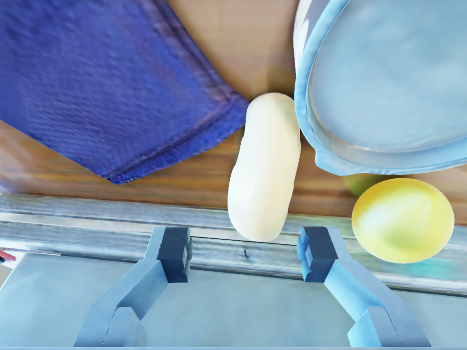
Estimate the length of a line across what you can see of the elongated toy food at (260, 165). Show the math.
Actual span ≈ 2.6 cm
Opposite edges: (237, 159), (295, 174)
Apparent span = √((295 - 237)² + (174 - 159)²) = 60 px
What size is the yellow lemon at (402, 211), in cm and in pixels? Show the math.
Actual span ≈ 4.0 cm
Opposite edges: (402, 178), (402, 263)
Apparent span = 263 - 178 = 85 px
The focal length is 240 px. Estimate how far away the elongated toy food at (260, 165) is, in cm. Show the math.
Distance from the camera = focal length × actual span / apparent span = 240 × 2.6 / 60 = 10.4 cm
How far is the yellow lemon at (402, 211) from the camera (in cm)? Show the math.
Distance from the camera = focal length × actual span / apparent span = 240 × 4.0 / 85 = 11.3 cm
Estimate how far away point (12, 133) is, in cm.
13.3
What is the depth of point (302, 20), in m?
0.061
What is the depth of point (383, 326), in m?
0.070
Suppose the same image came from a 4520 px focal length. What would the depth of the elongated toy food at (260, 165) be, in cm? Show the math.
Distance from the camera = focal length × actual span / apparent span = 4520 × 2.6 / 60 = 195.9 cm
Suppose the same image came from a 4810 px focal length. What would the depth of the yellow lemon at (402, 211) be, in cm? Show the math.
Distance from the camera = focal length × actual span / apparent span = 4810 × 4.0 / 85 = 226.4 cm
